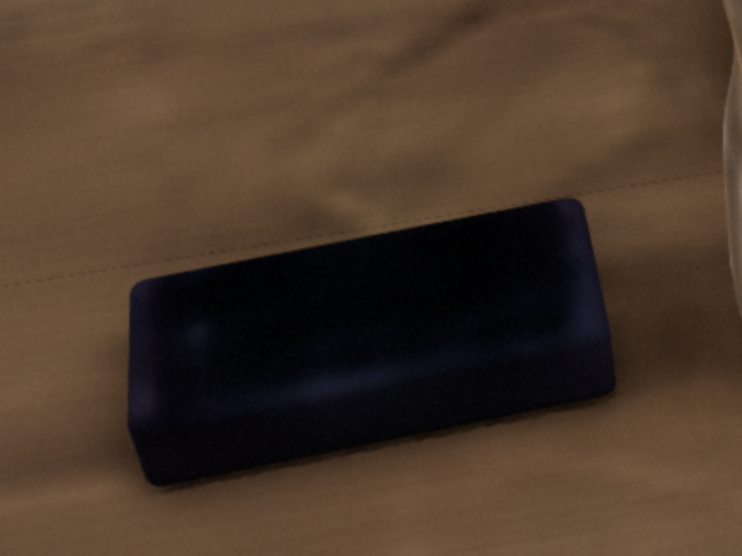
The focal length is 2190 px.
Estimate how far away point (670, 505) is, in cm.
58.5
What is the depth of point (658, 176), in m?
0.688
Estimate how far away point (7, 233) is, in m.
0.692
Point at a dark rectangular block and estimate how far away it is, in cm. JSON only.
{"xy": [421, 325], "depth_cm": 60.7}
